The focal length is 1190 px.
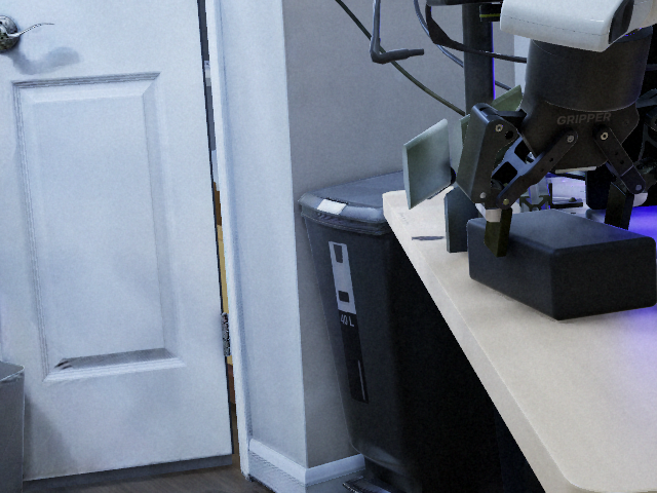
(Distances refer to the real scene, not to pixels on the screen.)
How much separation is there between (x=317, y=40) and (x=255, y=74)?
146 millimetres

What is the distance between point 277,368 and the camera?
91.16 inches

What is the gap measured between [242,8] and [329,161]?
332 millimetres

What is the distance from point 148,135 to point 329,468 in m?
0.75

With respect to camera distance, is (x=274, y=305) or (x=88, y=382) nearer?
(x=274, y=305)

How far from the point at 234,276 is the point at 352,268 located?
1.325 feet

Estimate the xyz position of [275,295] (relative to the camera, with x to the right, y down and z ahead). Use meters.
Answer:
(-0.102, 0.094, 2.278)

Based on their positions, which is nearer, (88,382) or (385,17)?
(385,17)

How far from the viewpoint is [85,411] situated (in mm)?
2451

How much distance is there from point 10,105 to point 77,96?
0.13 meters

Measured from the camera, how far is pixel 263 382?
2377mm

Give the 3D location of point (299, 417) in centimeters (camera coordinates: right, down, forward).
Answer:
(-5.6, 32.7, 227.1)

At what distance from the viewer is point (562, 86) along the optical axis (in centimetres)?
73.6

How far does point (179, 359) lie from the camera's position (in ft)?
8.14

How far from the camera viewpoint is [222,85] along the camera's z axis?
7.598ft

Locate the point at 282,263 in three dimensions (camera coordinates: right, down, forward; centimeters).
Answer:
(-8.6, 3.2, 223.5)

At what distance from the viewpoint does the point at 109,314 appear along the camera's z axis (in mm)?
2427

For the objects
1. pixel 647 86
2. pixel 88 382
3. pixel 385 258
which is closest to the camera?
pixel 647 86

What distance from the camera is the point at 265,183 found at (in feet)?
7.38

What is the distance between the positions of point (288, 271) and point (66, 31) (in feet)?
2.12

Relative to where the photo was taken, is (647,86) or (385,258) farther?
(385,258)

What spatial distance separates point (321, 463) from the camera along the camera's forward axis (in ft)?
7.52

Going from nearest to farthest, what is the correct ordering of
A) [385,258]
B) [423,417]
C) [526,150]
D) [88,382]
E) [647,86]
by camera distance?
1. [526,150]
2. [647,86]
3. [385,258]
4. [423,417]
5. [88,382]
